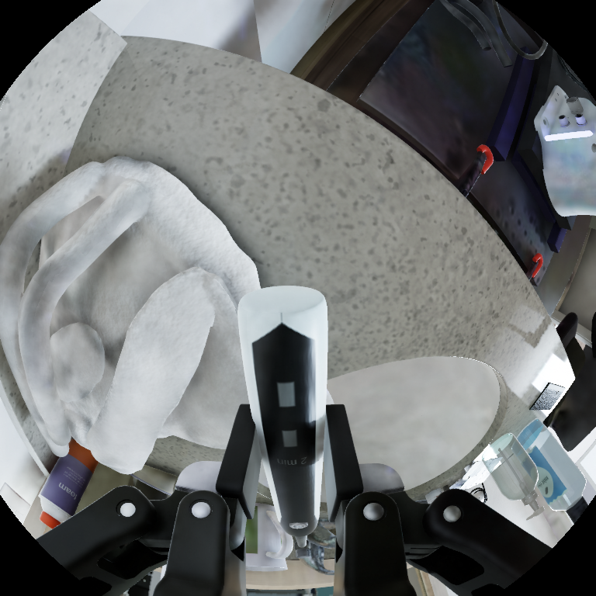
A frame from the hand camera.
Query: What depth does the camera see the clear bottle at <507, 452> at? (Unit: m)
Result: 0.25 metres from the camera.
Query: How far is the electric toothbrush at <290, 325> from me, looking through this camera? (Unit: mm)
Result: It's 53 millimetres away.
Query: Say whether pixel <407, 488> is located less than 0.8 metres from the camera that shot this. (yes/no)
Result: yes
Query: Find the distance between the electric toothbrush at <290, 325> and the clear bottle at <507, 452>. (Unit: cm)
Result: roughly 48 centimetres
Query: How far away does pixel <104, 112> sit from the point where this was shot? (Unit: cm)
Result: Its depth is about 10 centimetres.
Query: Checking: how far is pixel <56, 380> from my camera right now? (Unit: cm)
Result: 14 centimetres.
